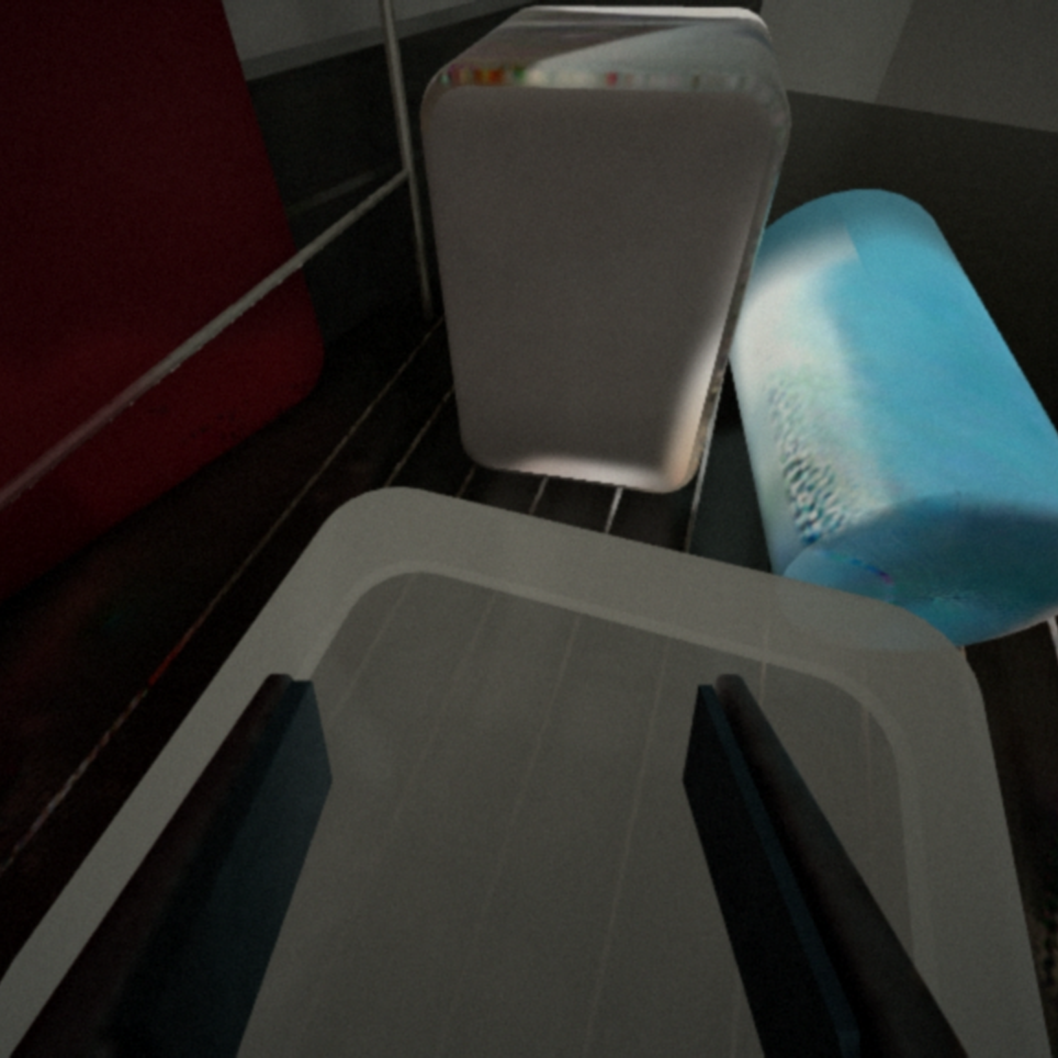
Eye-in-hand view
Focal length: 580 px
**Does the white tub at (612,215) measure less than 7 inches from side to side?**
yes

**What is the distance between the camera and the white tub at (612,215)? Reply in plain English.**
The camera sees the white tub at (612,215) at a depth of 0.151 meters.

